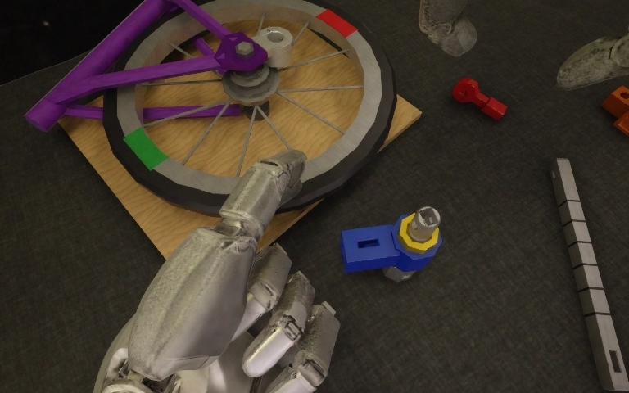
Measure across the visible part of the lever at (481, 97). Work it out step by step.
Actual size ≈ 5.8 cm
Endpoints: (455, 85), (506, 110)
Size in pixels = √((506 − 455)² + (110 − 85)²) = 57 px
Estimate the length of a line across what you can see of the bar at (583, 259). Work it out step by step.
Actual size ≈ 19.8 cm
Endpoints: (558, 158), (616, 390)
Size in pixels = √((616 − 558)² + (390 − 158)²) = 239 px
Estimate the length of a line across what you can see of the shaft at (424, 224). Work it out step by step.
Actual size ≈ 1.6 cm
Endpoints: (413, 217), (434, 231)
Size in pixels = √((434 − 413)² + (231 − 217)²) = 25 px
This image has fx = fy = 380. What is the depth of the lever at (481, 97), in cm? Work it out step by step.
Distance from the camera = focal length × actual size ÷ size in pixels = 380 × 5.8 ÷ 57 = 38.7 cm
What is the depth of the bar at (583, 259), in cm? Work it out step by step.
Distance from the camera = focal length × actual size ÷ size in pixels = 380 × 19.8 ÷ 239 = 31.5 cm
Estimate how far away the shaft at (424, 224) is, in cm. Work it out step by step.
Distance from the camera = focal length × actual size ÷ size in pixels = 380 × 1.6 ÷ 25 = 24.3 cm
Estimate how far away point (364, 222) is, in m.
0.349
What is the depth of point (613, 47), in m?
0.152
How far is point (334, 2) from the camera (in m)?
0.491
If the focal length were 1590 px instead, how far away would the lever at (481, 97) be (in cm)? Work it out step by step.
Distance from the camera = focal length × actual size ÷ size in pixels = 1590 × 5.8 ÷ 57 = 161.8 cm
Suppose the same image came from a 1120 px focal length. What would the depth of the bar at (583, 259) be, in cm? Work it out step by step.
Distance from the camera = focal length × actual size ÷ size in pixels = 1120 × 19.8 ÷ 239 = 92.8 cm
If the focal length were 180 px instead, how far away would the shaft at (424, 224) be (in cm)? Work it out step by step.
Distance from the camera = focal length × actual size ÷ size in pixels = 180 × 1.6 ÷ 25 = 11.5 cm
